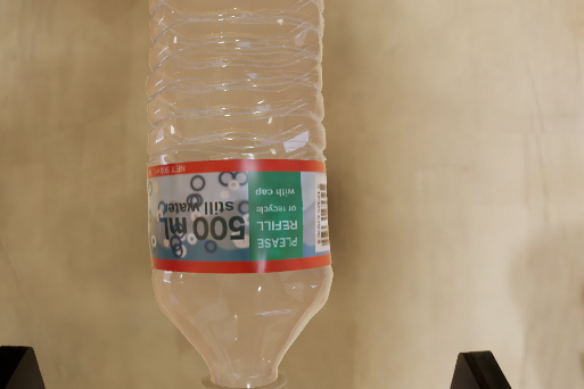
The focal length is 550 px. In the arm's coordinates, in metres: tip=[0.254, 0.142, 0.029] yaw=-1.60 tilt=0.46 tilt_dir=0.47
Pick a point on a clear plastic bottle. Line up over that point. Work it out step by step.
Clear plastic bottle: at (227, 66)
Spot straight below the gripper: (291, 314)
Gap right in the image ~ -0.018 m
Gap up in the image ~ 0.077 m
Image right, in the arm's axes = (cos(yaw), sin(yaw)) = (cos(-1.60), sin(-1.60)) = (-0.029, -1.000)
Image up, in the arm's axes = (-sin(yaw), cos(yaw)) = (1.000, -0.029)
Move = gap right * image right + gap up * image up = -0.018 * (-0.029, -1.000) + 0.077 * (1.000, -0.029) = (0.078, 0.016) m
Goal = tip + move = (0.254, 0.142) + (0.078, 0.016) = (0.332, 0.158) m
Length of the move = sqrt(0.078**2 + 0.016**2) = 0.080 m
Lined up already (within 0.02 m)? 0.080 >= 0.02, so no
